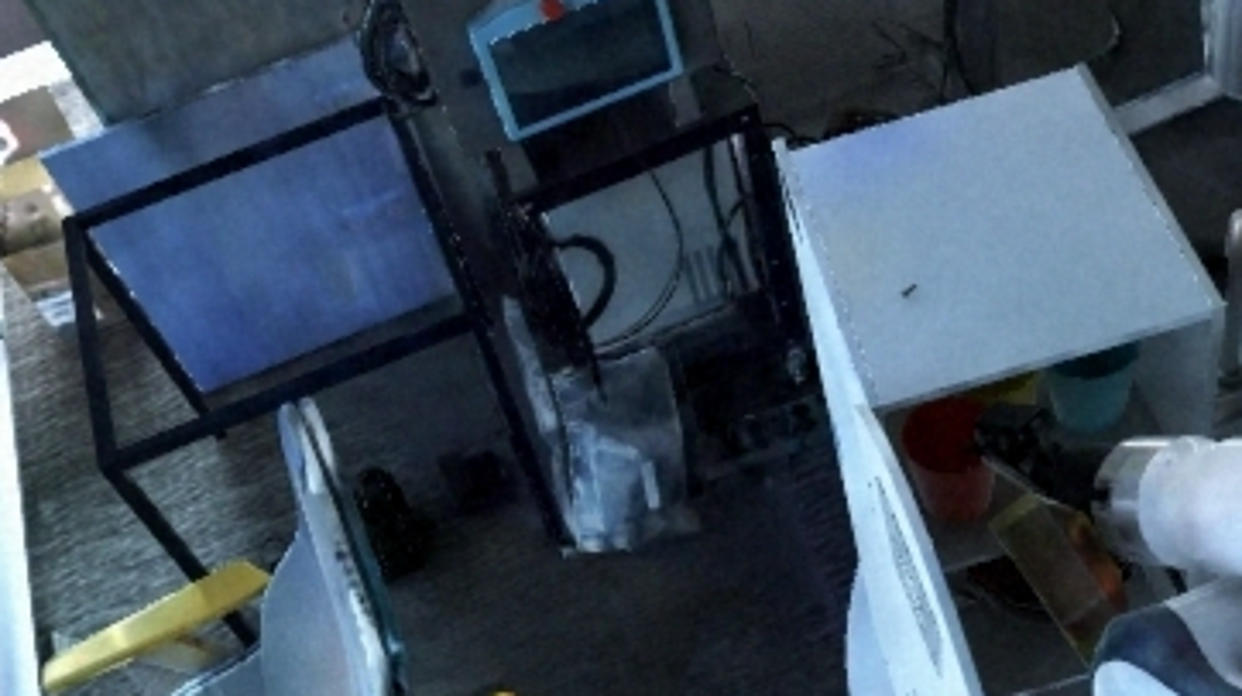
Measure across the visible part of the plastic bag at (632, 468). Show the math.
Physical size: about 35.7 cm
Opposite edges: (612, 363), (647, 541)
Size in the image = sqrt((647 - 612)^2 + (541 - 363)^2) = 181 px
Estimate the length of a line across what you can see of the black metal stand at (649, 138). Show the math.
Physical size: about 48.0 cm
Opposite edges: (508, 235), (743, 75)
Size in the image = sqrt((743 - 508)^2 + (235 - 75)^2) = 284 px
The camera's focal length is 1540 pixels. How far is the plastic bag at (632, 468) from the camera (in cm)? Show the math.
Distance = focal length * physical size / size in the image = 1540 * 35.7 / 181 = 303.7 cm
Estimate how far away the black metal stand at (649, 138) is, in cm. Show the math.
Distance = focal length * physical size / size in the image = 1540 * 48.0 / 284 = 260.3 cm
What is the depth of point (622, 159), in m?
2.546
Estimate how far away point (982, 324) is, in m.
1.094
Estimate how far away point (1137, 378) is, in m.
1.310
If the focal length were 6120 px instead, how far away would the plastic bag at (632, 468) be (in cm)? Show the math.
Distance = focal length * physical size / size in the image = 6120 * 35.7 / 181 = 1207.1 cm
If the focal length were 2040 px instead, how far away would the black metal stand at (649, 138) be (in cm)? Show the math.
Distance = focal length * physical size / size in the image = 2040 * 48.0 / 284 = 344.8 cm
